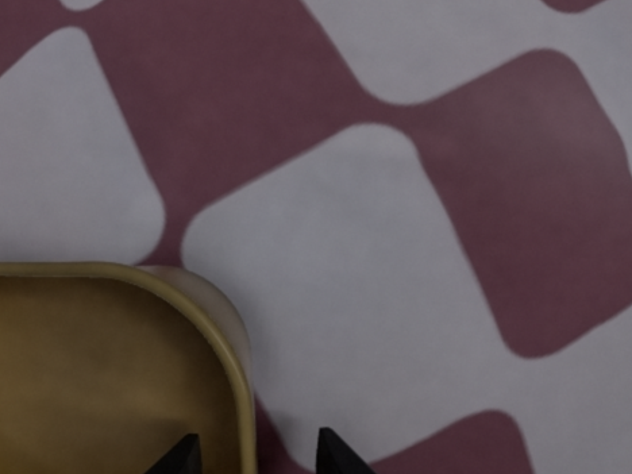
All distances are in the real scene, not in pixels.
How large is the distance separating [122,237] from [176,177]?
1.01 inches

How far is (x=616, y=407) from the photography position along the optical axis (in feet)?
0.377

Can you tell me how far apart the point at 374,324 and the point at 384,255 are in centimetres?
2.0

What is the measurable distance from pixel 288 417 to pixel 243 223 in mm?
60

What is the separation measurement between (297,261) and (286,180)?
0.023m

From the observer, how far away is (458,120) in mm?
115

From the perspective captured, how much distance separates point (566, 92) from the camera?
11.2cm

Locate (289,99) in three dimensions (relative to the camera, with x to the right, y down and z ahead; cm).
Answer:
(-0.7, -3.9, 11.7)

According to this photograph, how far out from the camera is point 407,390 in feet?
0.389

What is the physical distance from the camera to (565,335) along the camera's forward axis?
0.115 m

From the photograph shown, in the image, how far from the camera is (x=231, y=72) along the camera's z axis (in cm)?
11.7

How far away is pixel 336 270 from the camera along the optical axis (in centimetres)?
11.8

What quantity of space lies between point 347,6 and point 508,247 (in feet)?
0.279

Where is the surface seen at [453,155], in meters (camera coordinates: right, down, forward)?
(0.039, -0.023, 0.115)

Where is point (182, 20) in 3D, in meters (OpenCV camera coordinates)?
(-0.040, -0.069, 0.118)

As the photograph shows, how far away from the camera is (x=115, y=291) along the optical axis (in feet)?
0.376

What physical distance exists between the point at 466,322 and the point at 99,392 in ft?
0.376

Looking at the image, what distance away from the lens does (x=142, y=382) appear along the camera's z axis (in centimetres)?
11.5
